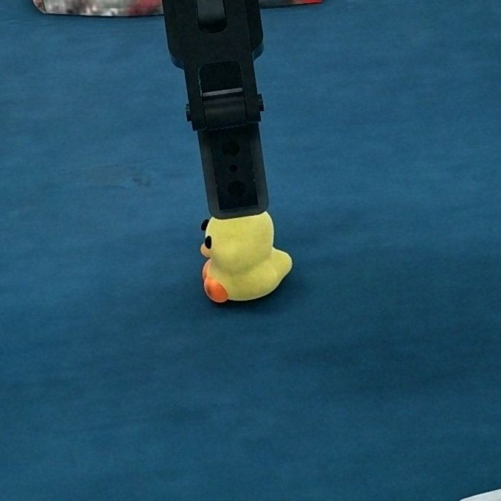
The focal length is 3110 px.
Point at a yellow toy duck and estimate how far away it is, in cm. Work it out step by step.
Position in the image: (231, 268)
Opposite edges: (207, 261), (284, 252)
Size in the image = √((284 − 207)² + (261 − 252)²) = 78 px
Real size ≈ 3.0 cm
Distance from the camera = focal length × real size / size in the image = 3110 × 3.0 / 78 = 119.6 cm
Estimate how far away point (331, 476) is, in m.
1.060
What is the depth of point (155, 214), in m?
1.261
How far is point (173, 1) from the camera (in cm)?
110.6
